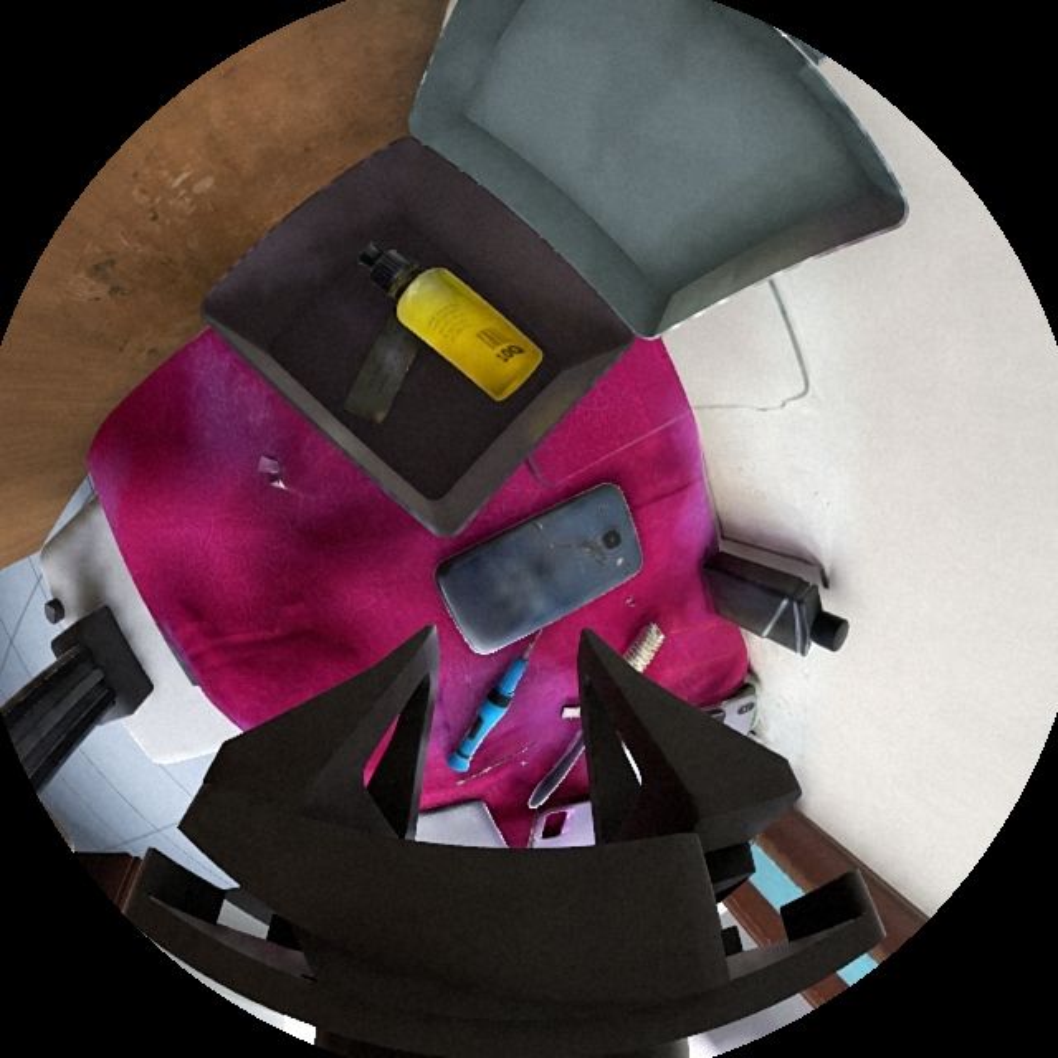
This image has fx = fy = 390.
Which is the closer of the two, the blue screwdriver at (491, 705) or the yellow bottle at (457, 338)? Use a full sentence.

Of the blue screwdriver at (491, 705) and the yellow bottle at (457, 338), the shallower in depth is the yellow bottle.

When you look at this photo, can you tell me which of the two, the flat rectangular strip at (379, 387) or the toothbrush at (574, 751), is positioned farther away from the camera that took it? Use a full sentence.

In this photo, of the flat rectangular strip at (379, 387) and the toothbrush at (574, 751), the more distant one is the toothbrush.

